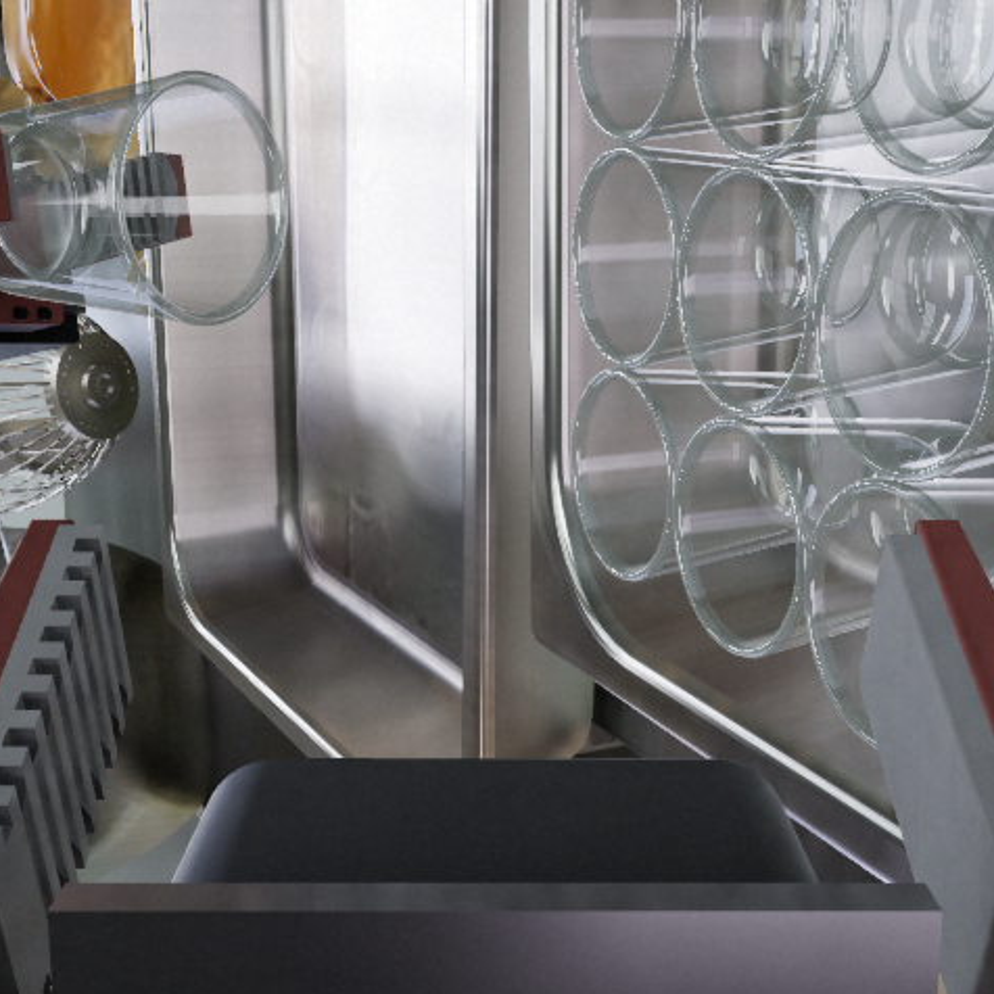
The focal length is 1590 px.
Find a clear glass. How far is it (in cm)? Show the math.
Pixel: (151, 205)
Edges: (10, 170), (287, 211)
Size in the image = √((287 − 10)² + (211 − 170)²) = 280 px
Real size ≈ 5.9 cm
Depth = focal length × real size ÷ size in the image = 1590 × 5.9 ÷ 280 = 33.5 cm
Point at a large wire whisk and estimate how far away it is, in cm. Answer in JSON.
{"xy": [95, 406], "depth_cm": 117.9}
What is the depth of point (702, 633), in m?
0.389
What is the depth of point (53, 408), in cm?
115.9
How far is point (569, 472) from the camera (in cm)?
41.5
